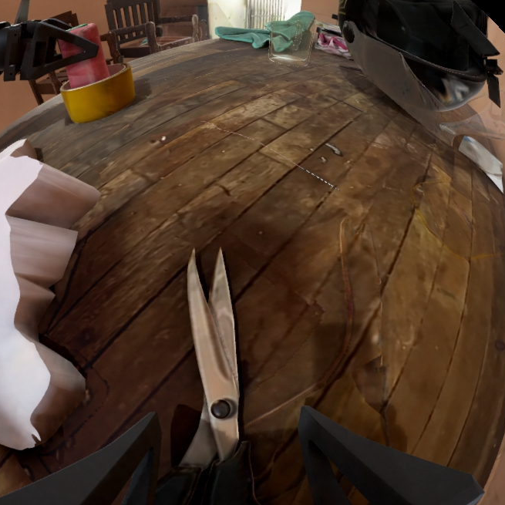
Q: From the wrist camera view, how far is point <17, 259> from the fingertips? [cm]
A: 14.5
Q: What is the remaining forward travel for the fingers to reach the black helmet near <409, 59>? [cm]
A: 15.7
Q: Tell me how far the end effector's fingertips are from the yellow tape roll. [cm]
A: 33.0
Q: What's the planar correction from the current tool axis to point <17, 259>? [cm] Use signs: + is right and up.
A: -12.3, 6.4
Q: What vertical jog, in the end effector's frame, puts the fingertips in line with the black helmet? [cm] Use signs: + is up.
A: 30.2
